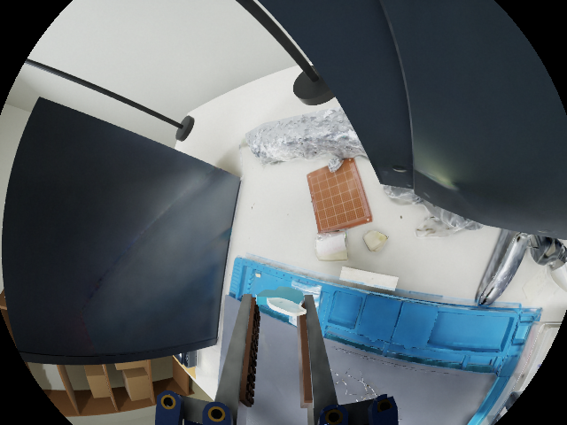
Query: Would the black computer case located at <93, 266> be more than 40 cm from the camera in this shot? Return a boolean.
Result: False
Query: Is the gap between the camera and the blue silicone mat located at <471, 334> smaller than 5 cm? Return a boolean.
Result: False
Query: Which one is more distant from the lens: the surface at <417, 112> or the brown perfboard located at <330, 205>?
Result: brown perfboard located at <330, 205>
